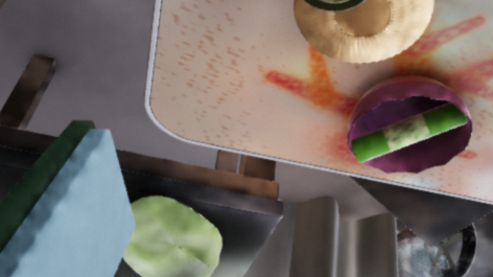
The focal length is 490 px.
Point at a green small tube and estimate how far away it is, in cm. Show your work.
Location: (408, 133)
Endpoints: (404, 119), (413, 143)
Apparent size = √((413 − 404)² + (143 − 119)²) = 26 px
Real size ≈ 1.4 cm
Distance = focal length × real size ÷ apparent size = 490 × 1.4 ÷ 26 = 26.4 cm
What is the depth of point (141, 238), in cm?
50.4
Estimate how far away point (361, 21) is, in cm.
19.2
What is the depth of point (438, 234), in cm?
105.8
